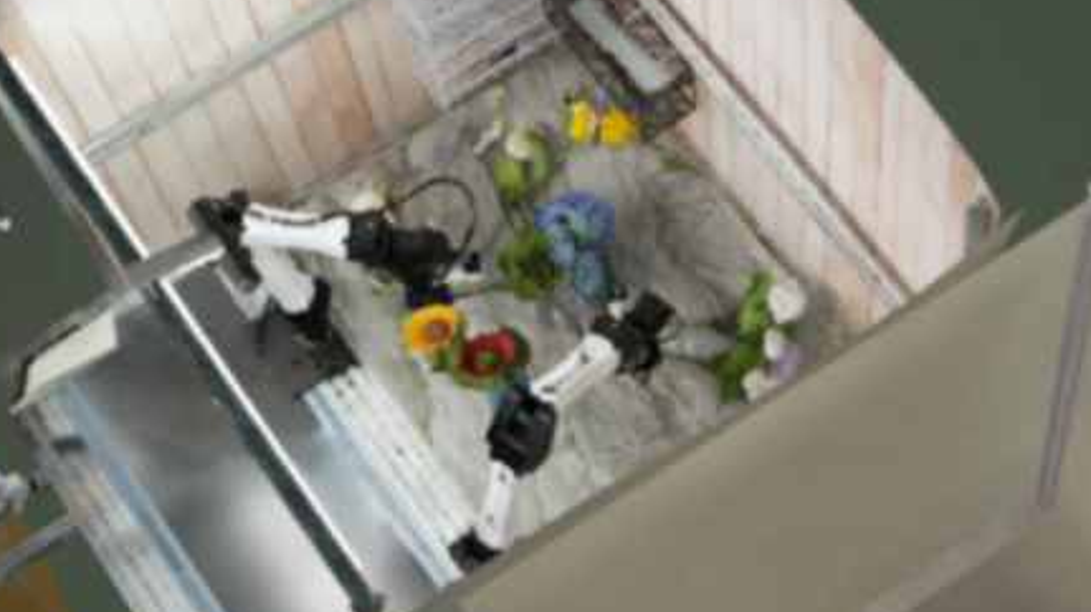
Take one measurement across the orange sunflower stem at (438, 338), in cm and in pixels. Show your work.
Real size: about 10.1 cm
Edge pixels: (407, 335), (465, 342)
Apparent size = sqrt((465 - 407)^2 + (342 - 335)^2) = 58 px
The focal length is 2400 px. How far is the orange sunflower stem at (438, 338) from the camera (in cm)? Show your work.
Depth = focal length * real size / apparent size = 2400 * 10.1 / 58 = 417.9 cm
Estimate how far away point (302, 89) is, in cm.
439.9
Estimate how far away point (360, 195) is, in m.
4.482
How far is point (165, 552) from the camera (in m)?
4.288
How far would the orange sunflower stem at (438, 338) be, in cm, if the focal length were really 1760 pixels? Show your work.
Depth = focal length * real size / apparent size = 1760 * 10.1 / 58 = 306.5 cm
